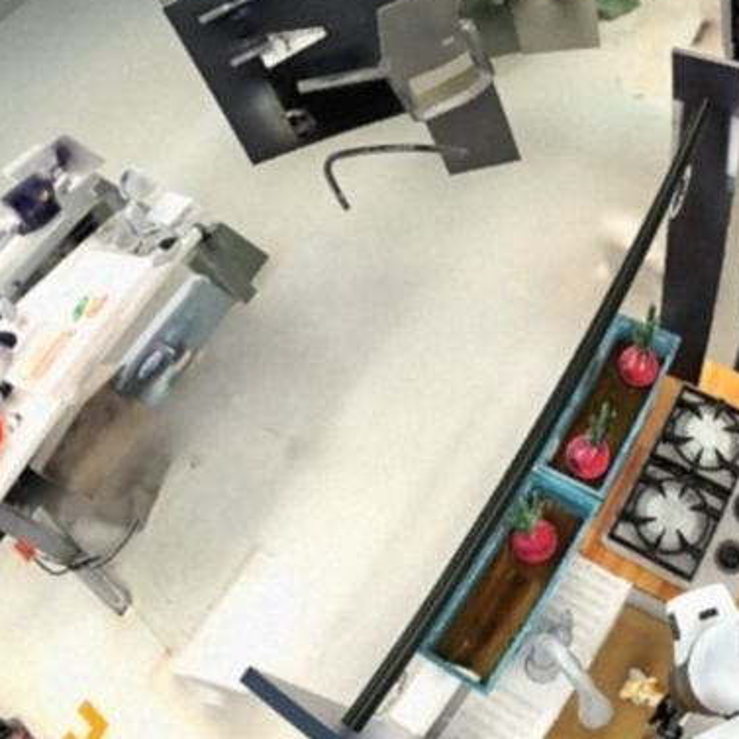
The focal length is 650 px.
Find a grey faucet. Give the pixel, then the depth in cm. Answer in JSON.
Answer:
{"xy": [551, 649], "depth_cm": 59.9}

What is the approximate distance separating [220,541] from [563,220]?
1434 millimetres

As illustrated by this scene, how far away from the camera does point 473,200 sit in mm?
2157

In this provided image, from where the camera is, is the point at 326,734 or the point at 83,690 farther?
the point at 83,690

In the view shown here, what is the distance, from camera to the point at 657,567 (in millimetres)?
795

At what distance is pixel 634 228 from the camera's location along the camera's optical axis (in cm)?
189.4

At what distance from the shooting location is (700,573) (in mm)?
773

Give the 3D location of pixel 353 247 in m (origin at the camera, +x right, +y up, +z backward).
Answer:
(-0.050, 0.415, -2.192)

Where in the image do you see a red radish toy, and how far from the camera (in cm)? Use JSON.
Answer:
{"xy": [632, 363], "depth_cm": 81.7}

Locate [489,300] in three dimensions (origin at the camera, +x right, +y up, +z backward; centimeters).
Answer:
(35.2, 20.5, -189.2)

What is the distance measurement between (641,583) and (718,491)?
17.6 centimetres

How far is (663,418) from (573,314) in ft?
2.941

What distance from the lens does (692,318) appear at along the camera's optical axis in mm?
840

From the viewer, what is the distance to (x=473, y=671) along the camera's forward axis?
67.5 centimetres

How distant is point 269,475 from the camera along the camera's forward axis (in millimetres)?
1770

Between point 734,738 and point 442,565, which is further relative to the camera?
point 442,565

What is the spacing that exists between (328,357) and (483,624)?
1315mm

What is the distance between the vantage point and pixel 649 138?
2.108 metres

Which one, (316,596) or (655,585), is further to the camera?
(316,596)
